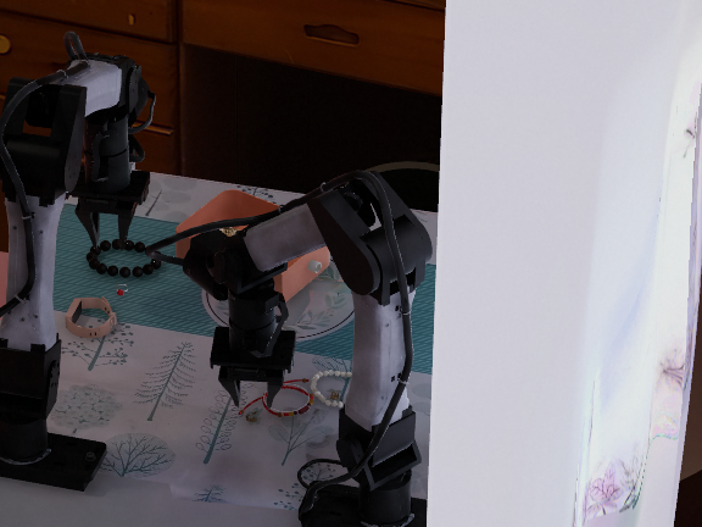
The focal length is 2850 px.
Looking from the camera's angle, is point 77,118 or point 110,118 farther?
point 110,118

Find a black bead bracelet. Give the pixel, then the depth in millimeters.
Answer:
(99, 268), 3847 millimeters

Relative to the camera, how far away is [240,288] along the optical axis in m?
3.405

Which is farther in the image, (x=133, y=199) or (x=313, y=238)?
(x=133, y=199)

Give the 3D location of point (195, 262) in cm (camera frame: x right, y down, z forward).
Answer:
(-19.0, -0.1, 348.2)

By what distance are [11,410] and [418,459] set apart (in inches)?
19.66

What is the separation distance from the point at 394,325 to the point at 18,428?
51.4 cm

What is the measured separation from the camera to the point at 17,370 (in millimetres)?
3433

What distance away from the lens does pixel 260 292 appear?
3427mm

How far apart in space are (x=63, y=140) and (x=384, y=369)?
467 mm

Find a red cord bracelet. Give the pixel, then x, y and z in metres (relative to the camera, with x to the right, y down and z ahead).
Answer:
(300, 411), at (-0.064, 0.187, 3.596)

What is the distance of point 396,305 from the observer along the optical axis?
3229mm

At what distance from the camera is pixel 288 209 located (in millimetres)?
3325

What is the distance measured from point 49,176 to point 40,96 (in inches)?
3.81

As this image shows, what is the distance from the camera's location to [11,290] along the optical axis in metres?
3.413

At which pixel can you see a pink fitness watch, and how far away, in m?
(106, 327), 3.739 m

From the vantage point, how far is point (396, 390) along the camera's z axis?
129.20 inches

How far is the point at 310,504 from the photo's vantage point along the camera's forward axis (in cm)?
339.8

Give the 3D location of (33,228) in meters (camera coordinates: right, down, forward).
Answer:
(-0.377, -0.041, 3.383)

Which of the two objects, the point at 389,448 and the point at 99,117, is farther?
the point at 99,117
